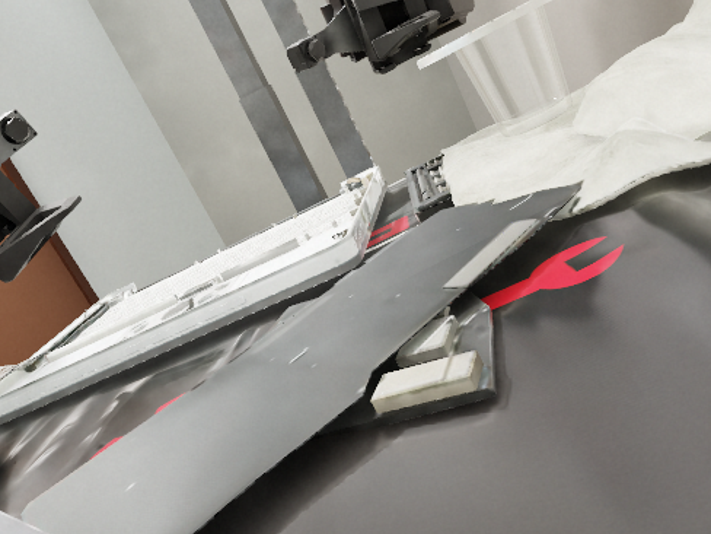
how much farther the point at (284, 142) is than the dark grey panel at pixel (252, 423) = 790 millimeters.
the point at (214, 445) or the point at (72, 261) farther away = The point at (72, 261).
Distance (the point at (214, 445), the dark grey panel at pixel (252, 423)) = 16 millimeters.
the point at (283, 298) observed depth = 446 millimeters.
